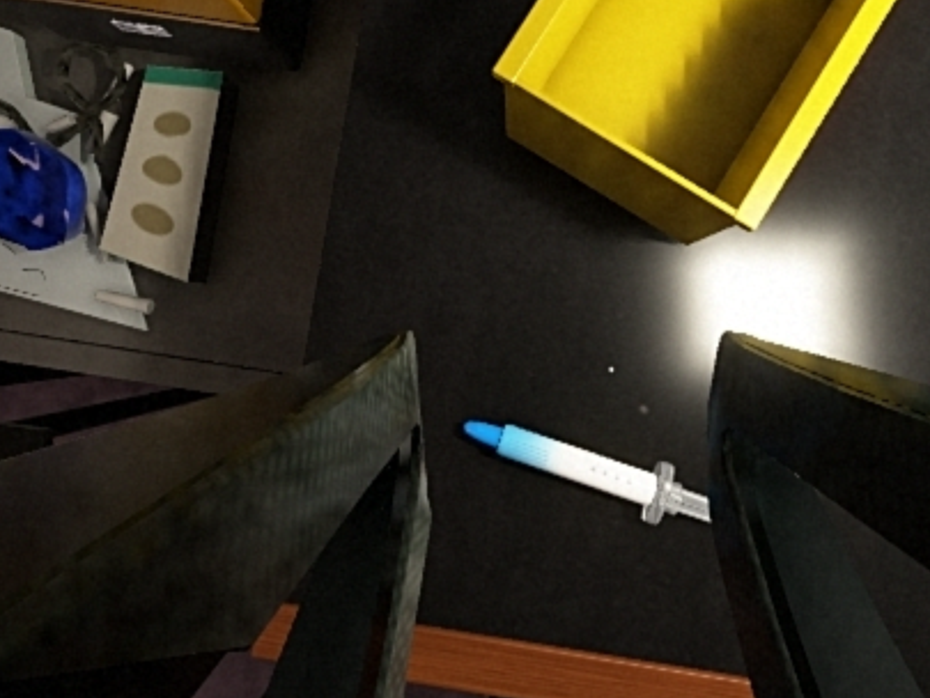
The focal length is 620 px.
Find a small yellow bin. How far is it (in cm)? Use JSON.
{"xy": [660, 95], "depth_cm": 31.6}
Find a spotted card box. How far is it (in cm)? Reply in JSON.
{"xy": [171, 237], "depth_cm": 48.1}
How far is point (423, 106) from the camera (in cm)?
32.1
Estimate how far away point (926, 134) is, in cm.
31.7
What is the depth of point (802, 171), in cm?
31.6
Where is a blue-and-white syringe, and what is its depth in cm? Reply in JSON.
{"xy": [515, 439], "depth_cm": 29.5}
